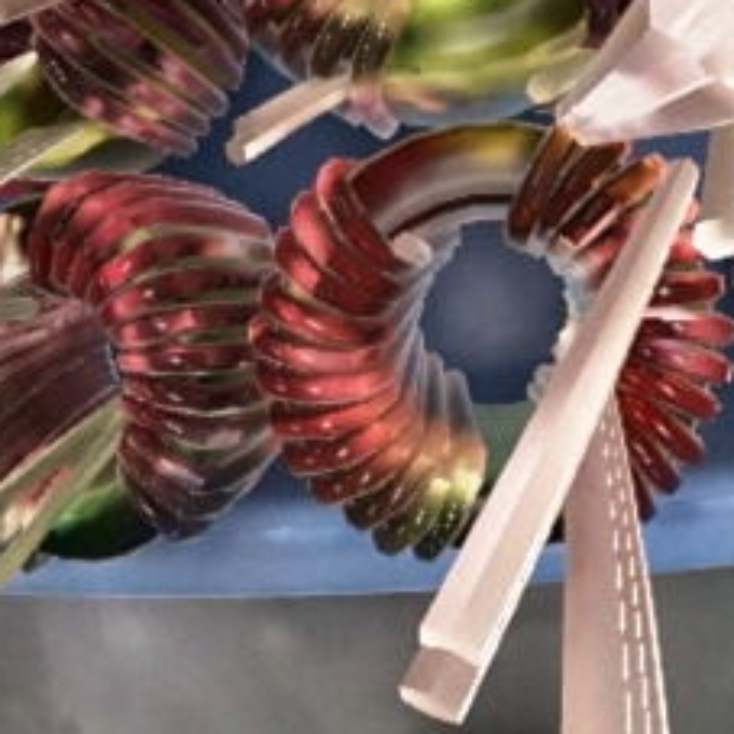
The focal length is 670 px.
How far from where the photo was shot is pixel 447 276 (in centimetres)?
9.1

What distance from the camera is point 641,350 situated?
5.3 cm

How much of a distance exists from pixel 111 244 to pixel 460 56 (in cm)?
3.5

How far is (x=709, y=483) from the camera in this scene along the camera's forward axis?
66 mm

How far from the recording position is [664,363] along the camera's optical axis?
0.05m

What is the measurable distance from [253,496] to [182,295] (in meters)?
0.03

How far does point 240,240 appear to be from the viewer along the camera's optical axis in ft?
0.24

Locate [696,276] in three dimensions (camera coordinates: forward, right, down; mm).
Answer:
(51, 27, -8)

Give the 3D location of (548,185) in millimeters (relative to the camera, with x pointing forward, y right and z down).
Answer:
(51, 14, -14)

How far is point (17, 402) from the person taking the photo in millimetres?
75

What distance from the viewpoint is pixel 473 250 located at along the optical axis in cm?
9.0

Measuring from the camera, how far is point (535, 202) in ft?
0.17

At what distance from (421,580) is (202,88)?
0.06m

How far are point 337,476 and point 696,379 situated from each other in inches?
1.28

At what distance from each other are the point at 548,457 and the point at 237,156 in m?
0.04

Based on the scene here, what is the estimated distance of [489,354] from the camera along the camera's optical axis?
0.300ft

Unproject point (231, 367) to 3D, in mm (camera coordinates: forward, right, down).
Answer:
(63, -13, 0)
